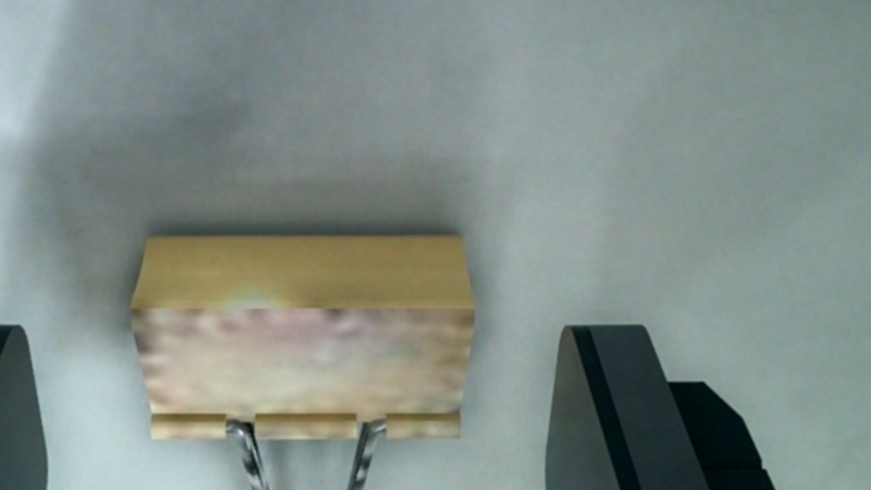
- What lateral correction lines the TCP up with the spot at (262, 261)? Use a full sentence.
- The horizontal offset in the image from the tool tip to the spot at (262, 261) is 3 millimetres left.
- What advance is still needed to bring the fingertips level with the pale yellow binder clip? Use a full sentence.
- In the pointing direction, the distance still to close between the jaws and the pale yellow binder clip is 7 millimetres.
- Along the tool's pointing axis, how far past the tip is the spot at (262, 261)? Use a full sentence.
- The fingertips would draw level with the spot at (262, 261) after a forward move of 14 millimetres.
